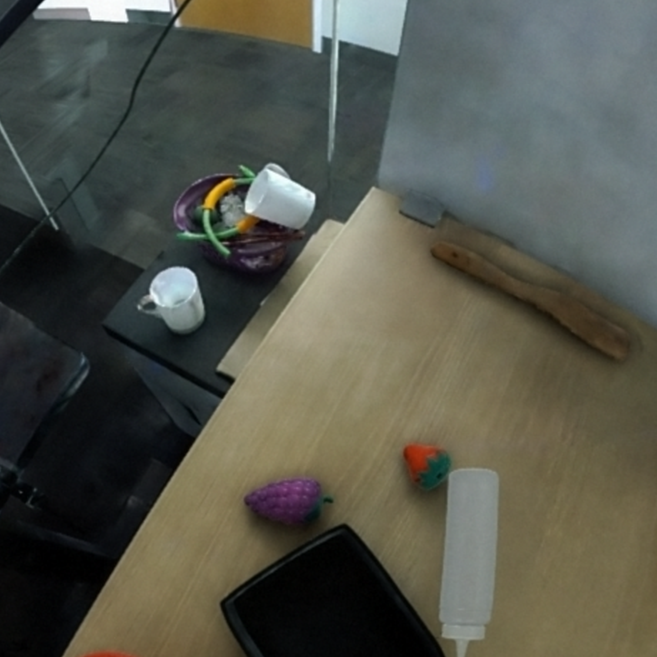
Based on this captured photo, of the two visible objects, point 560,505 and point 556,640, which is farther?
point 560,505

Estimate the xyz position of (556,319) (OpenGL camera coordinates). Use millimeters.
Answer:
(288, 17, -582)

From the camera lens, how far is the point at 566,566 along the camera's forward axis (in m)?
0.437

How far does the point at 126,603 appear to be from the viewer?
1.329ft

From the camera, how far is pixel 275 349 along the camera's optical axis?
0.556 meters

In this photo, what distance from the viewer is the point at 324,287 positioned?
1.978 feet

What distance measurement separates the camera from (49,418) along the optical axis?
0.517m

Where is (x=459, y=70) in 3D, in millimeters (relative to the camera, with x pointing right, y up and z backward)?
(152, 304, -512)

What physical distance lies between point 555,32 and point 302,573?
1.991 ft

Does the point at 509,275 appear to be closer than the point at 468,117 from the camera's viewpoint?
No

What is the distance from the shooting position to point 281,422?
1.679 ft

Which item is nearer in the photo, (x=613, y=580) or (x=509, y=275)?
(x=613, y=580)

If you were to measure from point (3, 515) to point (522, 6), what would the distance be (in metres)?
1.547

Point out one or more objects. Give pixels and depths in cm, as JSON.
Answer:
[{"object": "white squeeze bottle", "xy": [463, 537], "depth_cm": 41.0}, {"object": "strawberry toy", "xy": [425, 471], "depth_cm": 44.9}, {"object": "wooden spatula", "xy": [603, 332], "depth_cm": 57.6}]

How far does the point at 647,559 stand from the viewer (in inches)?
17.23

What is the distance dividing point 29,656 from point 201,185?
3.987 ft

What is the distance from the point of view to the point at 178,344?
2.454ft

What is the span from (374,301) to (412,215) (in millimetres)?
157
